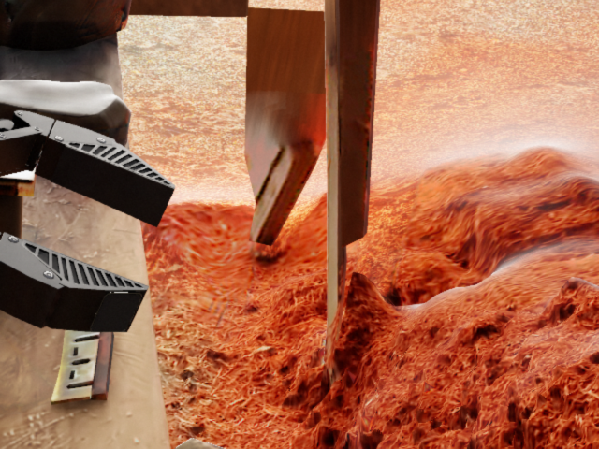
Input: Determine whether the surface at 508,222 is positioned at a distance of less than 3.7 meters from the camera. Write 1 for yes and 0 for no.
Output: 1
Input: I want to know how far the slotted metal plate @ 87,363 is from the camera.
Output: ~0.92 meters.
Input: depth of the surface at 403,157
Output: ~2.61 meters.
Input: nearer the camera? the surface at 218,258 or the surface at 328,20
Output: The surface at 328,20.
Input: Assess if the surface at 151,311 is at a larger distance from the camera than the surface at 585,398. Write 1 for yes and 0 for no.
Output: 0
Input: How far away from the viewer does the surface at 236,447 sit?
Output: ~2.02 meters.
